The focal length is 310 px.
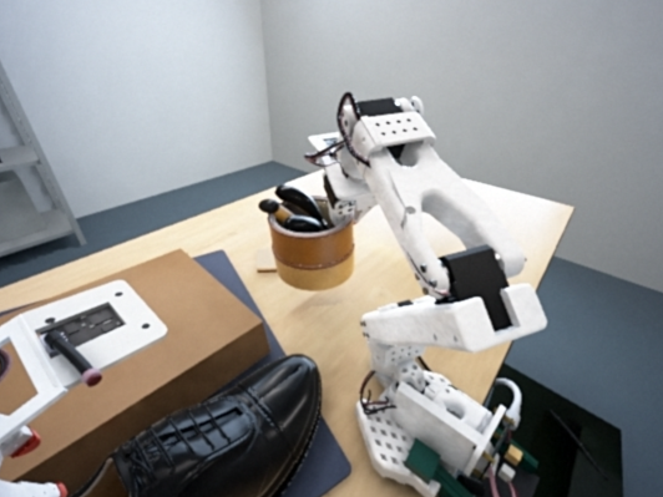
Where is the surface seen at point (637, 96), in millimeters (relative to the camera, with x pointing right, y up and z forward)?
(1360, 679, 1379)

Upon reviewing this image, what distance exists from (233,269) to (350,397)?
0.270 m

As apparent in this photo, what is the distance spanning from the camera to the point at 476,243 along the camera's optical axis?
0.189m

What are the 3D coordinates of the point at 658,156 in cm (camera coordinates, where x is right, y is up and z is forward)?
(148.3, 42.1, 142.1)

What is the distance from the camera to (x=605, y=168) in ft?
5.105

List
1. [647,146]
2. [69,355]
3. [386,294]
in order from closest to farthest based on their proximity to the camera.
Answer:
[69,355]
[386,294]
[647,146]

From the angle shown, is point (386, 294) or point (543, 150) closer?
point (386, 294)

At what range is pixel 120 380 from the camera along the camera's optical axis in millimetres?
270

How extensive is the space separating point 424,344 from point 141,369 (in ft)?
0.830

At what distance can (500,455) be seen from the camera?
1.022 ft

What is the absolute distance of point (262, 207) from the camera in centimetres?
35.2

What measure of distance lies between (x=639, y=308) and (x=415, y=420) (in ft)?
6.204

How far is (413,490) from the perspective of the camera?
261mm

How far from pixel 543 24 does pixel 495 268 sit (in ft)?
6.338

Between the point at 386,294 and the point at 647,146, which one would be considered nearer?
the point at 386,294

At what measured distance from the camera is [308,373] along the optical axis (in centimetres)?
29.2

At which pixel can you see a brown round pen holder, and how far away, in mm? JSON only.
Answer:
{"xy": [305, 260], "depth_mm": 341}

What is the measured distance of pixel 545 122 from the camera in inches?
63.99
